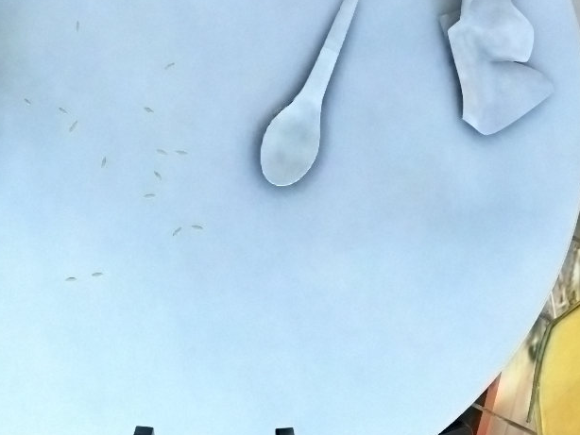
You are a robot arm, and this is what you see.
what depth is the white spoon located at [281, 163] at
~247 mm

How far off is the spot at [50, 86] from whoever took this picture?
~224 mm

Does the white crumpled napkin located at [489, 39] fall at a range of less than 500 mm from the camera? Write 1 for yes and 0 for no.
1

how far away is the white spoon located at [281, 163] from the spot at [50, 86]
~158 mm

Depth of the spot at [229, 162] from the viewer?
~248 mm

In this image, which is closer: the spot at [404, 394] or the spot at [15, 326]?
The spot at [15, 326]

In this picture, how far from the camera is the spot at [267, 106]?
~249 mm

